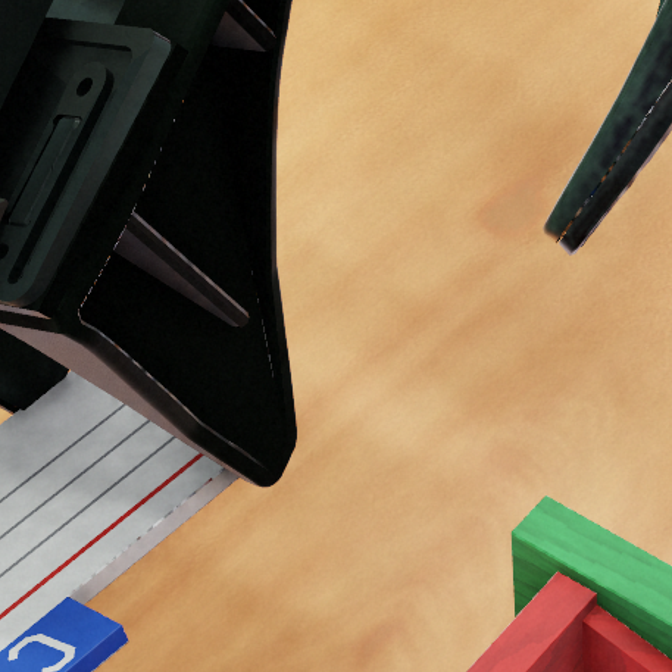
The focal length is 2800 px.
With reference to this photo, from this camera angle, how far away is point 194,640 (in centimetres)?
58.7

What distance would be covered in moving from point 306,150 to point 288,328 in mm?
59

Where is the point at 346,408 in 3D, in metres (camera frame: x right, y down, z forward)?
(0.002, 0.016, 0.627)

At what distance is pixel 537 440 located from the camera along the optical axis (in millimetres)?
616

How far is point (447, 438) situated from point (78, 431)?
4.27 inches

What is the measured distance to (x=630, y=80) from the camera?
0.331m

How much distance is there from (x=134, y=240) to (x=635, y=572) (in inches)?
3.88

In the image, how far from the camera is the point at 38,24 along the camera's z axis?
18.02 inches

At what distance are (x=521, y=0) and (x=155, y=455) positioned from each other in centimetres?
23.5

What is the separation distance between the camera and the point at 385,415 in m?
0.624

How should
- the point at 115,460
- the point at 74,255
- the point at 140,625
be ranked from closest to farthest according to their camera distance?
the point at 74,255 < the point at 115,460 < the point at 140,625

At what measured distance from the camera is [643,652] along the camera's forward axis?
0.450 m

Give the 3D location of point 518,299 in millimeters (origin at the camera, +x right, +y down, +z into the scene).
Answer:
(42, -8, 645)

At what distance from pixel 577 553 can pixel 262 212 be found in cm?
8.5

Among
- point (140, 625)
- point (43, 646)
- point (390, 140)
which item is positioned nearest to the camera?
point (43, 646)

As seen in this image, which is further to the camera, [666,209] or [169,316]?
[666,209]

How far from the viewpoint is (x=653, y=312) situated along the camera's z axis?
639 mm

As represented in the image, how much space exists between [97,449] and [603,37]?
0.227 m

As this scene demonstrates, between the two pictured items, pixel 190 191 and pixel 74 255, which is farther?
pixel 190 191

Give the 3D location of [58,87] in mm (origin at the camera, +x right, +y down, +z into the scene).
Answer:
(-46, -41, 464)

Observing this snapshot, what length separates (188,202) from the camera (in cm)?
48.6

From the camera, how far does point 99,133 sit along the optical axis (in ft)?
1.469

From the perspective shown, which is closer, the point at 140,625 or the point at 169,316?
the point at 169,316
